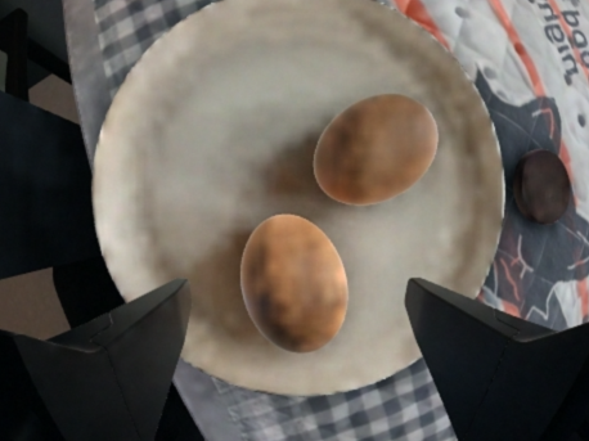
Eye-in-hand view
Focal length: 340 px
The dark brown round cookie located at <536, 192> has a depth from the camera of 0.16 meters.
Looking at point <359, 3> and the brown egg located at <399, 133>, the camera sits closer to the brown egg located at <399, 133>.
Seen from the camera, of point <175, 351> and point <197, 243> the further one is point <197, 243>.
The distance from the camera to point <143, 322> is 0.07 meters.
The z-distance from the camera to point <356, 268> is 0.16 meters.
